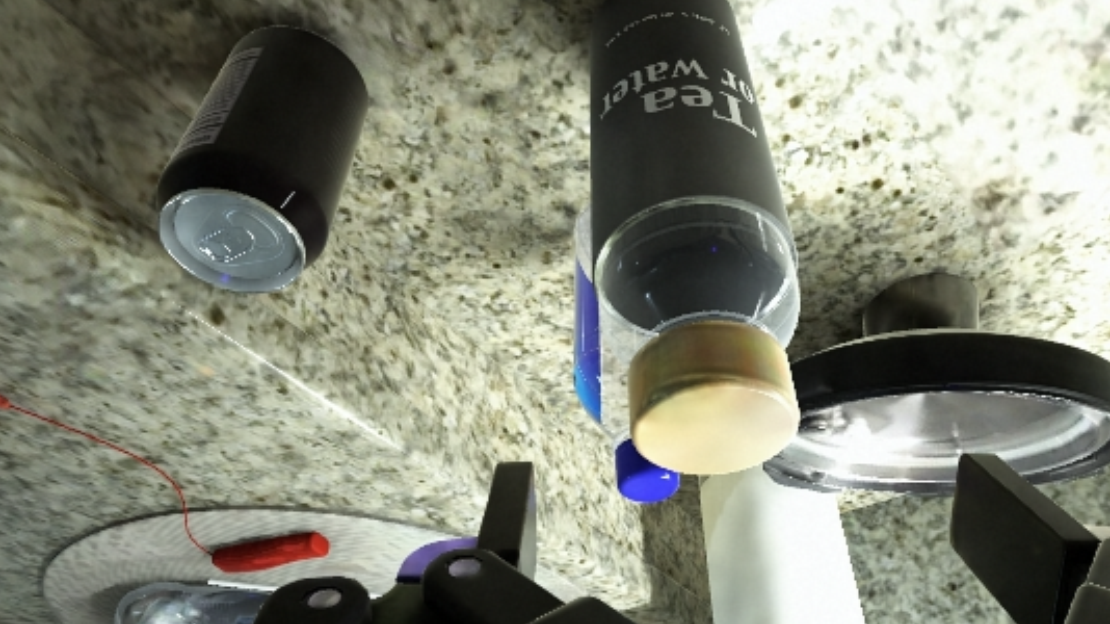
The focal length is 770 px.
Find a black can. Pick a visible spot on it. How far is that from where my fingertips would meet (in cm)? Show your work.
Where the fingertips would meet: pixel (732, 476), depth ≈ 17.0 cm
Black can: pixel (227, 211), depth ≈ 29.6 cm
Forward = object depth - fingertip depth = 29.6 - 17.0 = 12.6 cm
Right of the fingertips ≈ -17.6 cm
Down from the fingertips ≈ -8.1 cm
Straight-line distance = sqrt(forward^2 + right^2 + down^2) = sqrt(12.6^2 + (-17.6)^2 + (-8.1)^2) = 23.1 cm
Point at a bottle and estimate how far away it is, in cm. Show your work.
Pixel: (655, 61)
Opposite edges: (590, 174), (770, 153)
Size in the image = sqrt((770 - 590)^2 + (174 - 153)^2) = 181 px
True size ≈ 6.6 cm
Depth = focal length * true size / size in the image = 770 * 6.6 / 181 = 28.1 cm
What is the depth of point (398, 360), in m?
0.47
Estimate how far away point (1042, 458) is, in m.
0.52
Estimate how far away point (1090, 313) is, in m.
0.54
